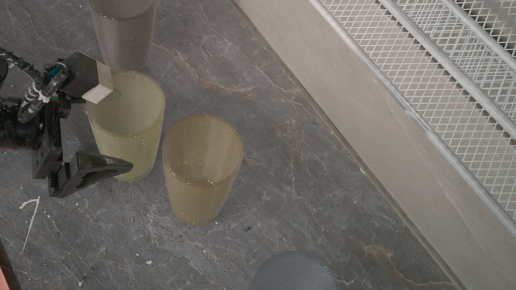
More than 100 mm wide: is that true of the tall amber glass seen at (201, 189)?
No
The white basket or the tall amber glass seen at (201, 189): which one is nearer the camera?
It's the white basket.
